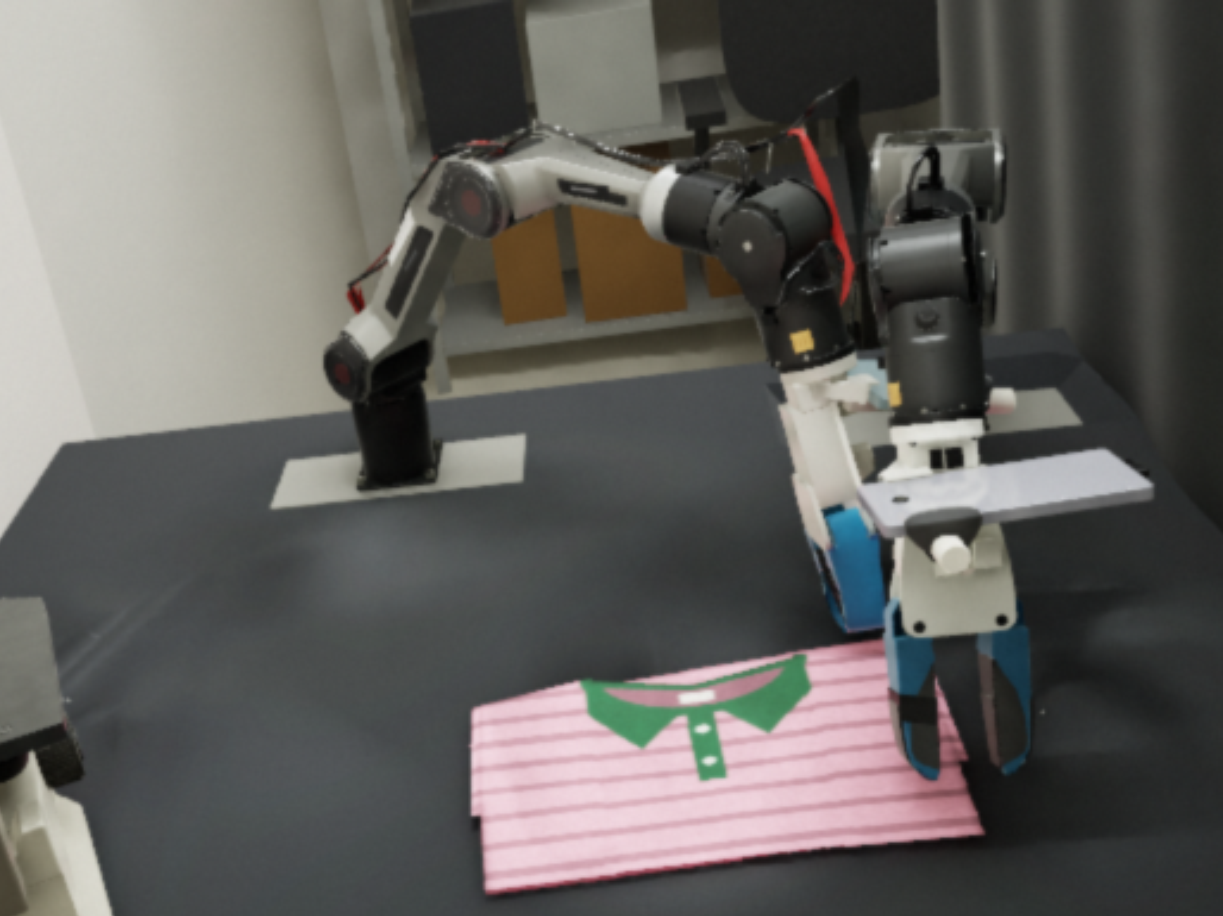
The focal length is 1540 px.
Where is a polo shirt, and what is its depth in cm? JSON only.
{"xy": [543, 779], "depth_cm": 104.6}
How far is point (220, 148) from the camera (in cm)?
259.0
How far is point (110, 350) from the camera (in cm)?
194.9
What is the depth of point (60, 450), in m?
1.733
